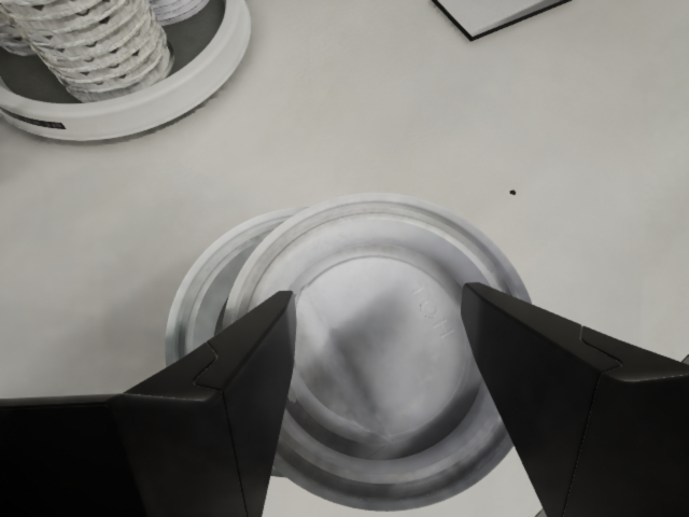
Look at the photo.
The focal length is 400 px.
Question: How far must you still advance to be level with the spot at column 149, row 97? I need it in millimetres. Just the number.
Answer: 225

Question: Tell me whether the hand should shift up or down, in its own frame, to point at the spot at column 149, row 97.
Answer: up

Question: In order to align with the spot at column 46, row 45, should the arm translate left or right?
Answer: left

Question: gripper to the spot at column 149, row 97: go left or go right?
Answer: left

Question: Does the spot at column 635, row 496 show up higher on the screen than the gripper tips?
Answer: no

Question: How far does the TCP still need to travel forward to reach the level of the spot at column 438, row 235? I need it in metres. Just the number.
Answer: 0.03

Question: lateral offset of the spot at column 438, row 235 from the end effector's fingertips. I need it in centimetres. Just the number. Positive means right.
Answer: 2

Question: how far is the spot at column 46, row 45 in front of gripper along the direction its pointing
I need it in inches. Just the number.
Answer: 8

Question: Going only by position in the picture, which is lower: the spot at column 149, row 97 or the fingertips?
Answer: the fingertips

